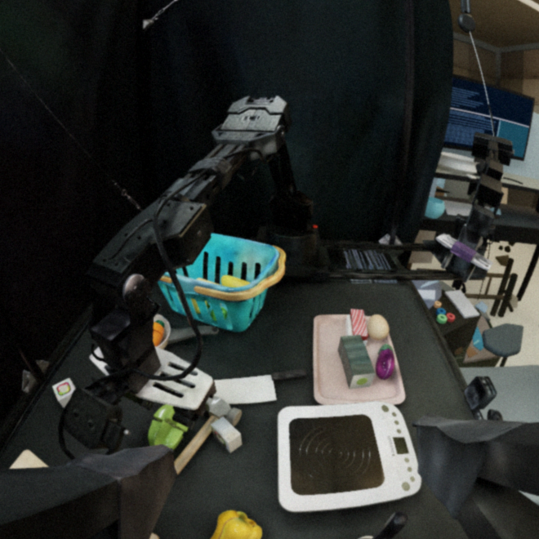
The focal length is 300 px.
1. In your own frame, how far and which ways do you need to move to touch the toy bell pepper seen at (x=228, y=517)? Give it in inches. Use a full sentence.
Using the gripper's own axes, the move from the fingertips to the toy bell pepper seen at (x=228, y=517) is 1.7 in left, 9.1 in down and 6.0 in forward.
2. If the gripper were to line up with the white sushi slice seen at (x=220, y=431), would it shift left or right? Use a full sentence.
For alignment with the white sushi slice seen at (x=220, y=431), the direction of travel is left.
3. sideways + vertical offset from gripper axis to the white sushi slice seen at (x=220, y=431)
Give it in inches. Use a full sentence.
The sideways and vertical offset from the gripper's axis to the white sushi slice seen at (x=220, y=431) is 2.4 in left and 7.3 in down.
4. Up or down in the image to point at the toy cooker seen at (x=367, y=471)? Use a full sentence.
The gripper, to aim squarely at the toy cooker seen at (x=367, y=471), must move in the image down.
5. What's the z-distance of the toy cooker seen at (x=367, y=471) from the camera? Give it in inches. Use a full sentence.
The estimated depth of the toy cooker seen at (x=367, y=471) from the camera is 10.5 in.
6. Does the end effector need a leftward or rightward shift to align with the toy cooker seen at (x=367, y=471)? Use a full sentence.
With the gripper as reference, the toy cooker seen at (x=367, y=471) sits to the right.
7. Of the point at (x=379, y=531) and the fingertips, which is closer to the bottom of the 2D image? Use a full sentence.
The point at (x=379, y=531) is nearer the bottom of the 2D image than the fingertips.
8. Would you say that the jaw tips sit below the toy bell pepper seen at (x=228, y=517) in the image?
No.
